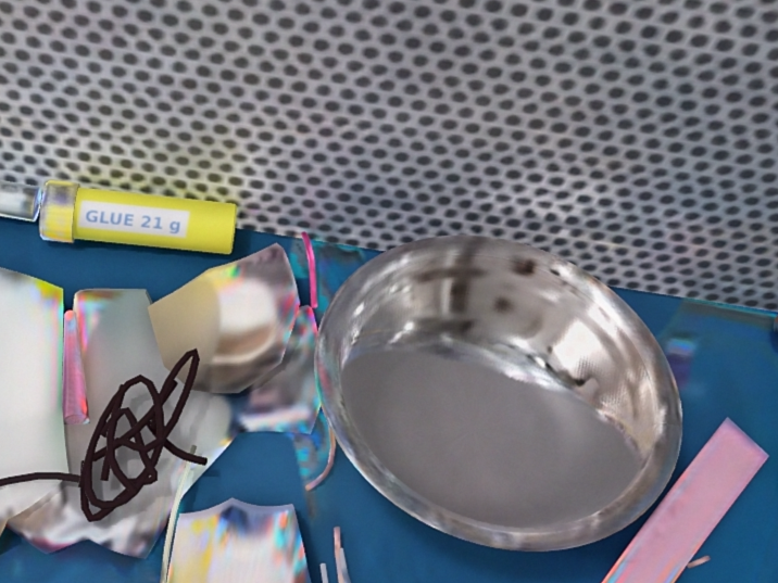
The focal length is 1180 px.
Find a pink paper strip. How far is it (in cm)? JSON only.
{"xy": [673, 545], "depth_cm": 55.5}
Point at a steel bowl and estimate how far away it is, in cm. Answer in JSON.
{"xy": [473, 419], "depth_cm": 58.1}
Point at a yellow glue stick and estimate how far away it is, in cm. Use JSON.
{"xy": [135, 214], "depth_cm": 59.5}
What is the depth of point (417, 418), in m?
0.577
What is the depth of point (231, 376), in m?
0.558
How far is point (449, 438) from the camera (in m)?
0.573
